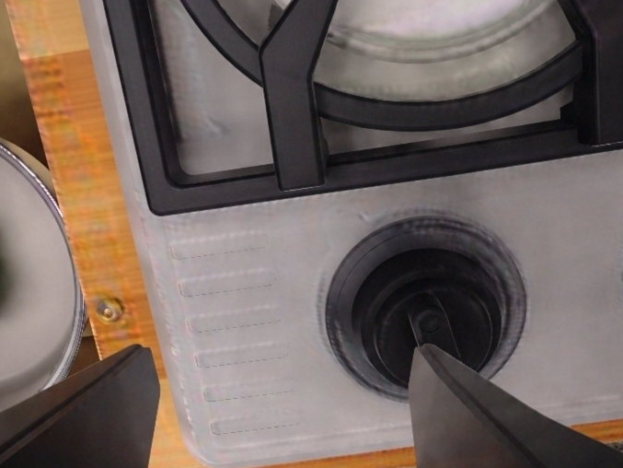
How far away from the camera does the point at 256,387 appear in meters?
0.19

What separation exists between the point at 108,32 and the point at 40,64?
0.03 metres

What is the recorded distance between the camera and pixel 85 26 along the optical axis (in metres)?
0.17

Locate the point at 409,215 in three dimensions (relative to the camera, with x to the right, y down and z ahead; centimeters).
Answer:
(2.3, -0.4, 17.4)

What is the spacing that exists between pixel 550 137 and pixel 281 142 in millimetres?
58

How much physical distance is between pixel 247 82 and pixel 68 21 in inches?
1.80

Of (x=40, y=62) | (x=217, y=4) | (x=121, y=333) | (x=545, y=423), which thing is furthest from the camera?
(x=121, y=333)

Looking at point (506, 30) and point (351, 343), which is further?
point (351, 343)

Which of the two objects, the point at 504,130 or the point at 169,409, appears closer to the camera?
the point at 504,130

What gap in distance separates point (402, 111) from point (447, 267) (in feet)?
0.12

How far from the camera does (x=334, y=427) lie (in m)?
0.19

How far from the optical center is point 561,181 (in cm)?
17.1

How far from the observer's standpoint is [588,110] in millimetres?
150

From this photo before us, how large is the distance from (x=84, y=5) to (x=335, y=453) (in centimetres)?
12.8

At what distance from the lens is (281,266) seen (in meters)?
0.18

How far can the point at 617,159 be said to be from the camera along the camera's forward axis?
170mm

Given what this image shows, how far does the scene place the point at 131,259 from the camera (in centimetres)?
19.0

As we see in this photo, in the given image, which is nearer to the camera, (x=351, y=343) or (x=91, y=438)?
(x=91, y=438)

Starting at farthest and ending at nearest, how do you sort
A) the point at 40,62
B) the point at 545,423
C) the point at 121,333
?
the point at 121,333
the point at 40,62
the point at 545,423

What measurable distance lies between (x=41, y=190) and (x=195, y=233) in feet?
0.17

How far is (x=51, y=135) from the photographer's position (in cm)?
18.0

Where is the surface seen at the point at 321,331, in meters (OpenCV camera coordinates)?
(0.003, 0.024, 0.183)

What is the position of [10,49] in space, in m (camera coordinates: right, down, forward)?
(-0.107, -0.066, 0.263)
